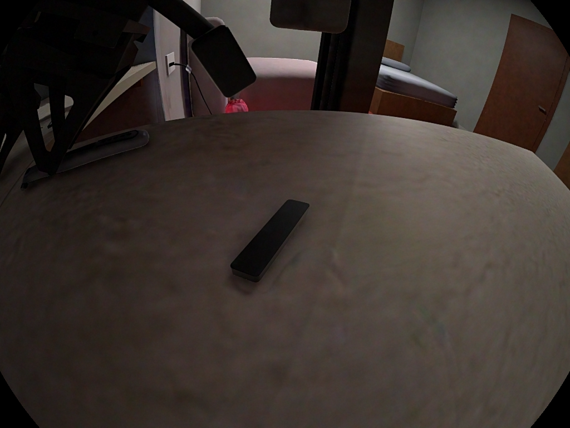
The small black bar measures 0.4 inches across.
